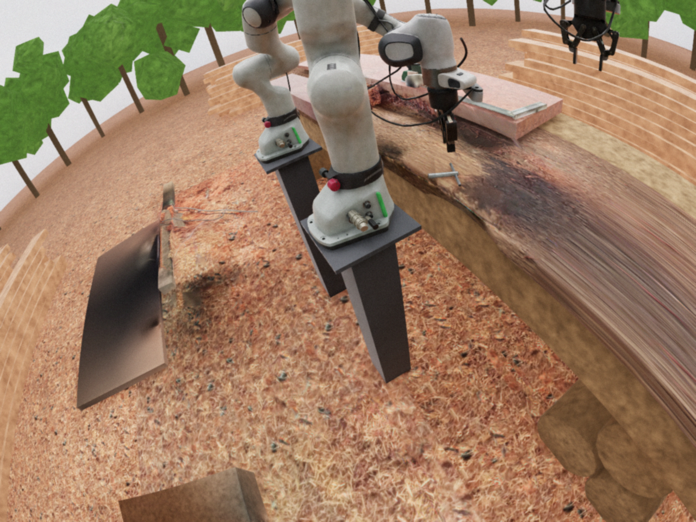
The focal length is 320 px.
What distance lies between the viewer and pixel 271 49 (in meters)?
0.866

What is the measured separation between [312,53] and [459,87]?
0.332m

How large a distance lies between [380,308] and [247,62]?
0.941m

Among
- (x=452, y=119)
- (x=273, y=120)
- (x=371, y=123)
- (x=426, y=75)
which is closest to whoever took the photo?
(x=371, y=123)

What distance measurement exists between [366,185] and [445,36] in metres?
0.393

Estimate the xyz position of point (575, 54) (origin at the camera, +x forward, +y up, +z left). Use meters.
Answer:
(0.482, 0.466, -0.513)

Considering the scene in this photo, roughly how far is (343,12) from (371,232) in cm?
47.4

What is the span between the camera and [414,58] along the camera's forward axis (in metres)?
0.612

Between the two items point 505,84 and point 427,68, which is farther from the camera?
point 505,84

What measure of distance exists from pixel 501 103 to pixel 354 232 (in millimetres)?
832

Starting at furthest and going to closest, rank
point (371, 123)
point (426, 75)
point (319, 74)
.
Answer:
point (426, 75)
point (371, 123)
point (319, 74)

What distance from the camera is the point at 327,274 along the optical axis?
1.637 m

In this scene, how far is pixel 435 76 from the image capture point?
63.0cm

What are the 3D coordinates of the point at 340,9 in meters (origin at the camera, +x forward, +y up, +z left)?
(0.427, 0.430, 0.013)

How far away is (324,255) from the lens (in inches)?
29.01

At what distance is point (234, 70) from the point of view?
0.929 metres

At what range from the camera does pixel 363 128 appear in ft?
1.938

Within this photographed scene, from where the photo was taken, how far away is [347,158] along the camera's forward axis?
0.639 metres

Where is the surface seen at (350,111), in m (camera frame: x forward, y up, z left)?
(0.505, 0.257, -0.004)

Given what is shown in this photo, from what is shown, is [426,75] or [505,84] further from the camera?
[505,84]

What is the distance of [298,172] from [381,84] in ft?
2.340

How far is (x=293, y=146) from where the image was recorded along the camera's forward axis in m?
1.161

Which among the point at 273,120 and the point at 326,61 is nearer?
the point at 326,61
